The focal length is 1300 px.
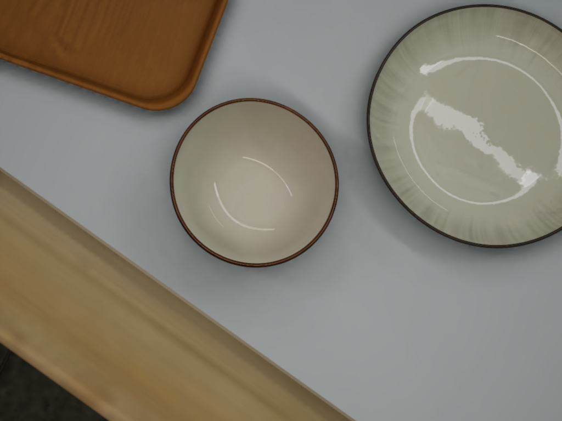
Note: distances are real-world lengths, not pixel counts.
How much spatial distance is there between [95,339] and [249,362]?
0.367ft

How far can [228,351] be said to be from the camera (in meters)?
0.939

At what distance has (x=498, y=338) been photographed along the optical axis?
3.052 ft

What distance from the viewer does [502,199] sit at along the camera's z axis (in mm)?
943

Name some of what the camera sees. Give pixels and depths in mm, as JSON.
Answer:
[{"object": "bowl", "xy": [222, 193], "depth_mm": 935}]

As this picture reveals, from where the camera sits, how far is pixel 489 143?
0.951 m

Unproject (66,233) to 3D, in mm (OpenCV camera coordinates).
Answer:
(-157, 17, 950)

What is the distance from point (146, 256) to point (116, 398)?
0.103 meters

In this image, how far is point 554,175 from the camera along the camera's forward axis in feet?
3.115

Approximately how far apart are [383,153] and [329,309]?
4.66 inches

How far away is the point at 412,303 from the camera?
0.932 metres

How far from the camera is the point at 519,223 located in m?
0.936

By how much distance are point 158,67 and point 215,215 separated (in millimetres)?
119

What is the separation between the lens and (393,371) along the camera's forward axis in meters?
0.922

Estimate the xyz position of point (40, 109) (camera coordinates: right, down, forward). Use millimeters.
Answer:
(-175, -73, 948)
